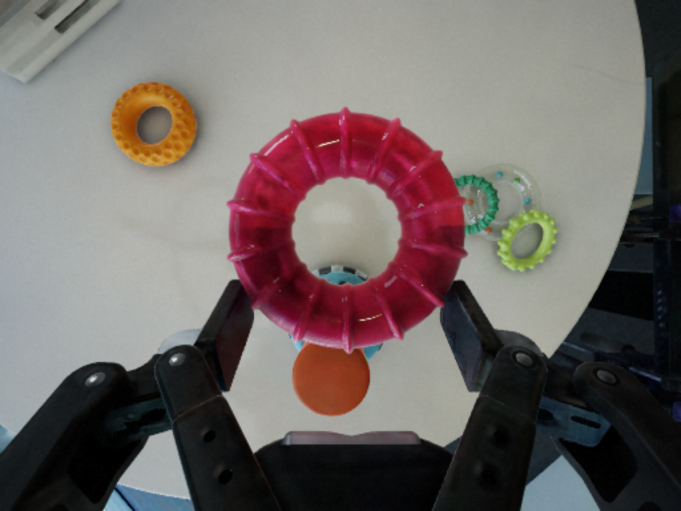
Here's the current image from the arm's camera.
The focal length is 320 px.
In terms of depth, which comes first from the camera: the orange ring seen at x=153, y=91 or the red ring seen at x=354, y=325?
The red ring
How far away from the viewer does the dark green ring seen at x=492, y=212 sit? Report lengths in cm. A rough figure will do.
32cm
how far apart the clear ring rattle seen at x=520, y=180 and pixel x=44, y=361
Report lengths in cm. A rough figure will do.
56cm
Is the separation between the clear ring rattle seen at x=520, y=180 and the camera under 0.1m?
No
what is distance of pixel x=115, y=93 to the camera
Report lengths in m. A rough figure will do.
0.36m
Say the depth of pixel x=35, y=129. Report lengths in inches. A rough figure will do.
14in
